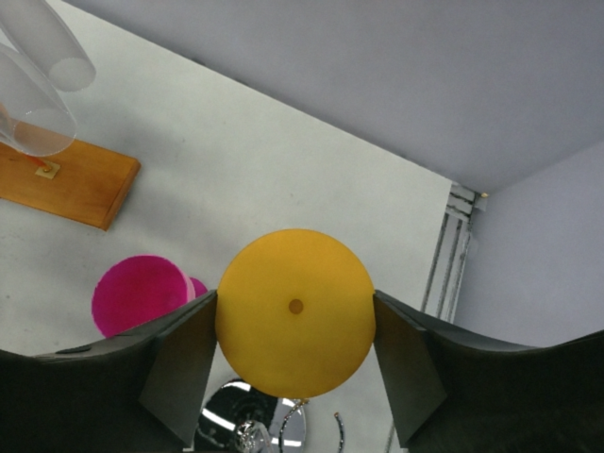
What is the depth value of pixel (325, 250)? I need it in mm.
142mm
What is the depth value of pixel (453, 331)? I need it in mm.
85mm
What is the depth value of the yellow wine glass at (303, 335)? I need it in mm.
132mm
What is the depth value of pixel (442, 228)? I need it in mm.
558mm
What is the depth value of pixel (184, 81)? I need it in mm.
528mm
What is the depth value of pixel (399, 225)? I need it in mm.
517mm
